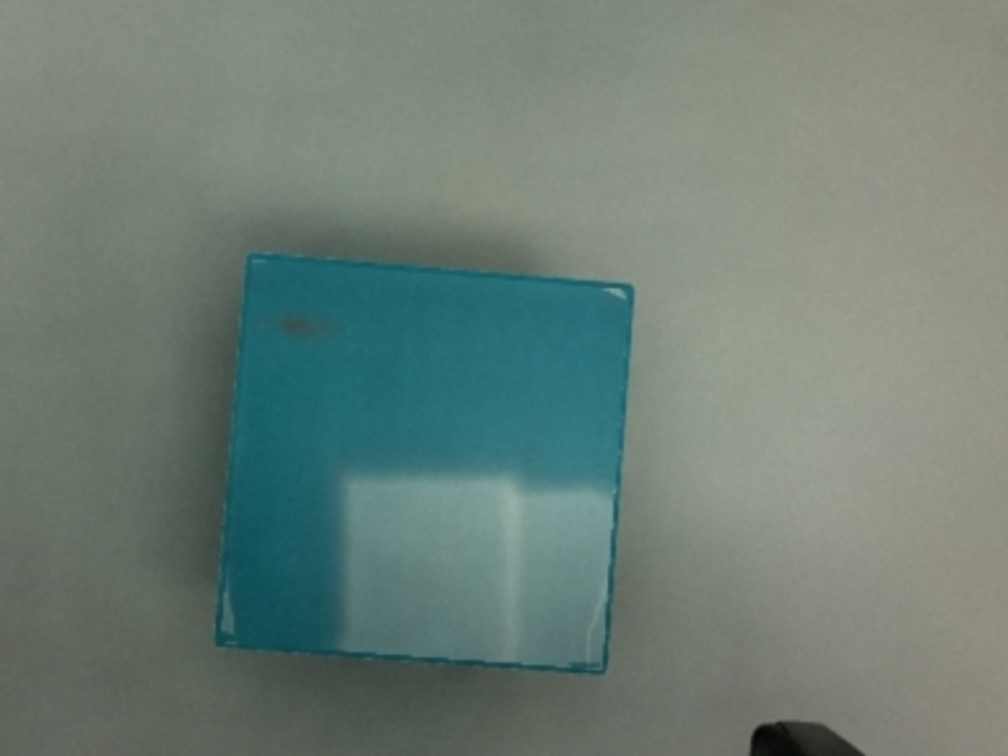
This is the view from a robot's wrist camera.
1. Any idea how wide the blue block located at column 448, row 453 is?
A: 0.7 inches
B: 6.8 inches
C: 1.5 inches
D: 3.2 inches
C
